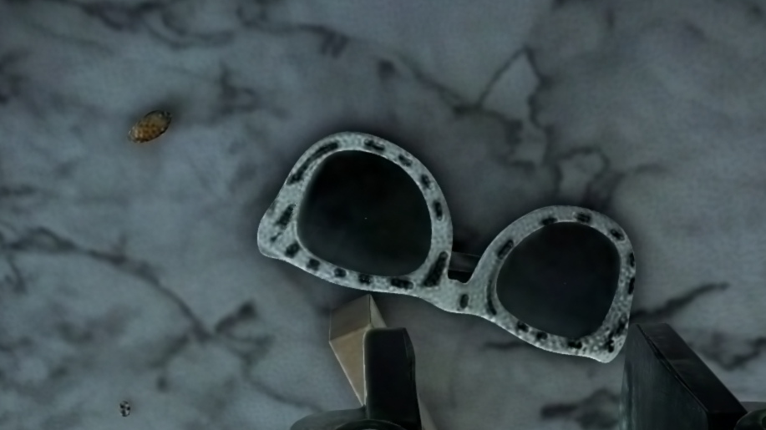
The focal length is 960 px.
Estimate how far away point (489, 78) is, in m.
0.282
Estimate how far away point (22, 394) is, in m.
0.326
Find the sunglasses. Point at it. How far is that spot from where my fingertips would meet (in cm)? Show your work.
Where the fingertips would meet: at (507, 371), depth: about 17.1 cm
Sunglasses: at (539, 312), depth: about 29.3 cm
Forward = object depth - fingertip depth = 29.3 - 17.1 = 12.2 cm
Right of the fingertips: about 2.9 cm
Down from the fingertips: about -1.4 cm
Distance = sqrt(forward^2 + right^2 + down^2) = sqrt(12.2^2 + 2.9^2 + (-1.4)^2) = 12.6 cm
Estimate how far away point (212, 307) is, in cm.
31.3
